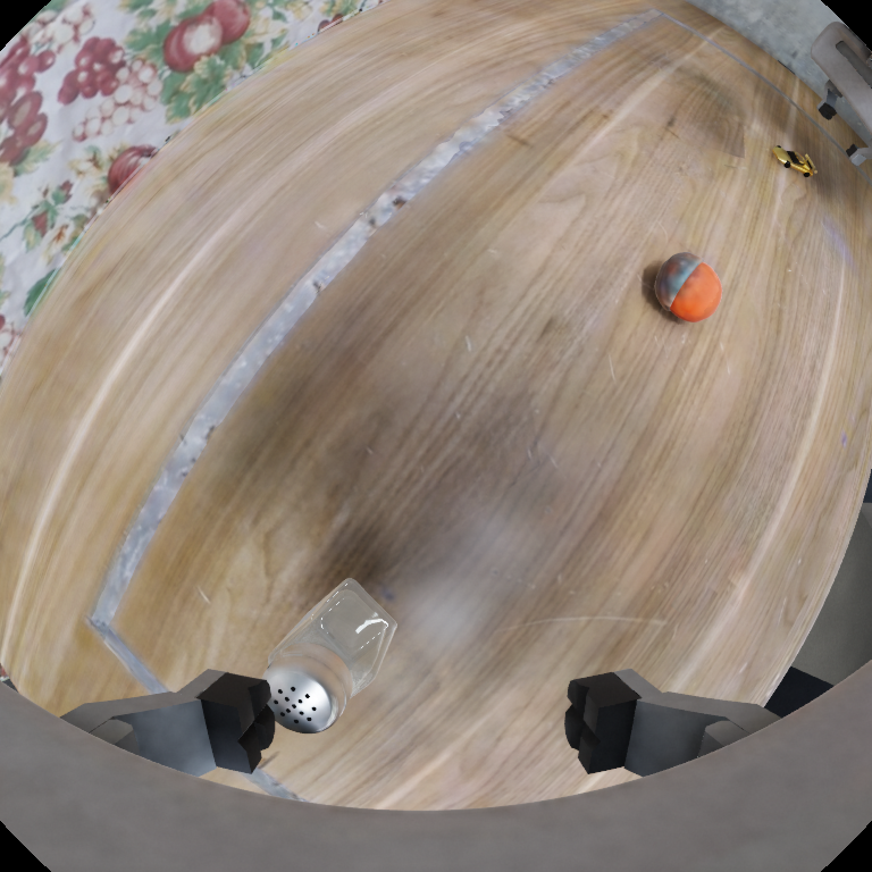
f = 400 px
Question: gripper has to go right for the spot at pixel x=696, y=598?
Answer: yes

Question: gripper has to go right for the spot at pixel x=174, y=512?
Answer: no

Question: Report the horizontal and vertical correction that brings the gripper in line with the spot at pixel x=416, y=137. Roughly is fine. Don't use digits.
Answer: left: one centimetre, up: thirty-one centimetres

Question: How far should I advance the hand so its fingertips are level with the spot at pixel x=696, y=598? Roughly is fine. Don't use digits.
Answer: thirteen centimetres

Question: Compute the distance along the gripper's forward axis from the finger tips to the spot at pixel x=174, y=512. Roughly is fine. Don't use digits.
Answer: fourteen centimetres

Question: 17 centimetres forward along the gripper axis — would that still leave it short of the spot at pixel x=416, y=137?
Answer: no

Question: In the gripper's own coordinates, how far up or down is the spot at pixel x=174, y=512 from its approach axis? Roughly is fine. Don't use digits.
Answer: up: three centimetres

